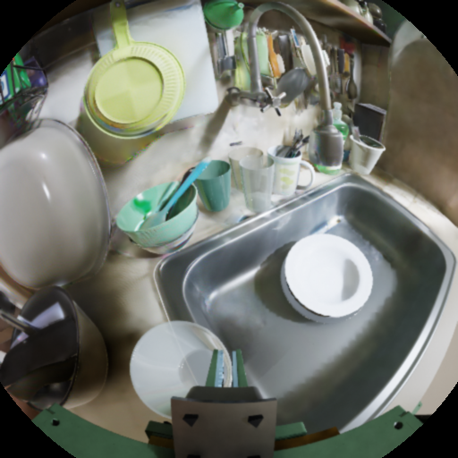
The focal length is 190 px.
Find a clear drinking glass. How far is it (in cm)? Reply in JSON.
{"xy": [261, 187], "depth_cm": 35.4}
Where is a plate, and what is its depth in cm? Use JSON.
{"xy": [297, 307], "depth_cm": 33.7}
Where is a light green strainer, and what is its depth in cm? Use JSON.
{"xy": [133, 73], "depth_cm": 17.8}
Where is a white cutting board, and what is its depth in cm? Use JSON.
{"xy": [175, 33], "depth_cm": 19.4}
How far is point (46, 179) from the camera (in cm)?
18.0
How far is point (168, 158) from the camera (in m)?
0.409
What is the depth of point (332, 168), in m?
0.473
